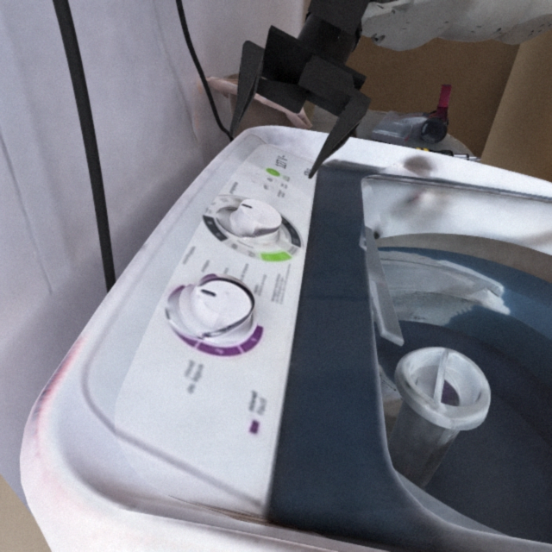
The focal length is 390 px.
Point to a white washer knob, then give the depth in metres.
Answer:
(250,224), 0.372 metres

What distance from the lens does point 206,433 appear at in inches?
8.57

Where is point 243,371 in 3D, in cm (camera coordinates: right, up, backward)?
(-2.2, -6.4, -25.9)

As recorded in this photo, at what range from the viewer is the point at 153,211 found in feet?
1.650

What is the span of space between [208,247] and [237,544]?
0.237 m

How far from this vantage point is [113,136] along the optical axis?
1.272ft

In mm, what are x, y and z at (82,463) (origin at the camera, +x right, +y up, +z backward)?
(-84, -82, -168)

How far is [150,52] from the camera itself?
0.448m

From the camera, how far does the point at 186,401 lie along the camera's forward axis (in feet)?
0.745

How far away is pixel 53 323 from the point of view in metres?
0.325

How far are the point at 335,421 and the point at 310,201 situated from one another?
31.4 centimetres

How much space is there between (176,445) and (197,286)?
4.23 inches

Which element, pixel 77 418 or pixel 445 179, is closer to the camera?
pixel 77 418

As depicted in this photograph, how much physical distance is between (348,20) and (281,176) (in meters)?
0.230

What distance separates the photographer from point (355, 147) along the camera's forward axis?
608mm

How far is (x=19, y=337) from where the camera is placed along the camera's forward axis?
288mm

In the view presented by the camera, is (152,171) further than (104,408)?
Yes

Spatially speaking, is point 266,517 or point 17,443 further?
point 17,443
